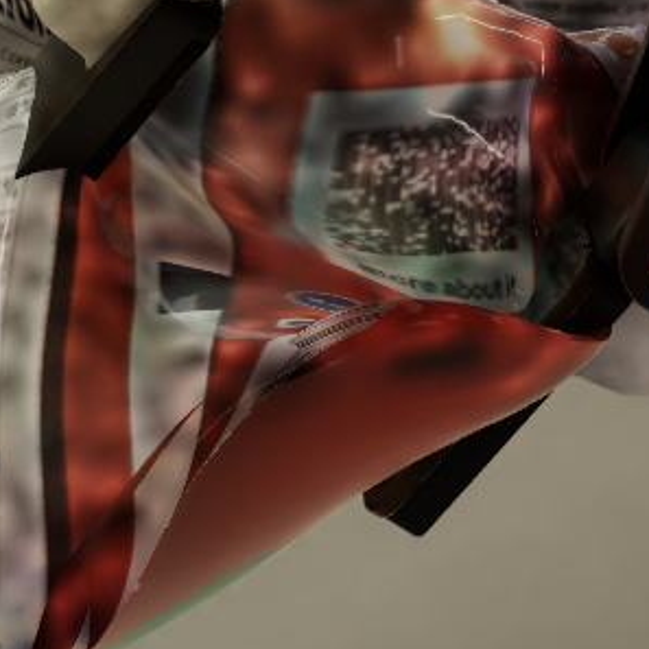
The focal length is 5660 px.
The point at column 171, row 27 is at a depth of 22 inches.
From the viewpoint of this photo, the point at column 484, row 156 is 24 inches away.
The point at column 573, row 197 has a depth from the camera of 23 inches.
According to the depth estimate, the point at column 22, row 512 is 22 inches from the camera.
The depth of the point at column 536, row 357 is 23 inches.
